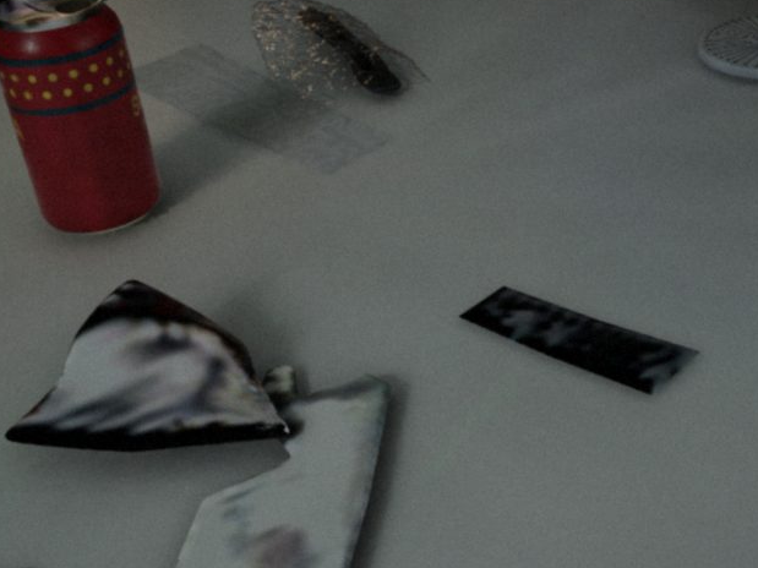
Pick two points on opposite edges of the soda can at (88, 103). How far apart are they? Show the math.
Actual size ≈ 6.5 cm
Opposite edges: (12, 122), (138, 91)
Size in the image = sqrt((138 - 12)^2 + (122 - 91)^2) = 130 px
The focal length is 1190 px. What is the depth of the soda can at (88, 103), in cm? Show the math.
Depth = focal length * actual size / size in the image = 1190 * 6.5 / 130 = 59.5 cm
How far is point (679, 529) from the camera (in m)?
0.43
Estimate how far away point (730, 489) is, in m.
0.45
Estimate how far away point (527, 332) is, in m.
0.54
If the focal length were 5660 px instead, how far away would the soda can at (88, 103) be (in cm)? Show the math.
Depth = focal length * actual size / size in the image = 5660 * 6.5 / 130 = 283.0 cm
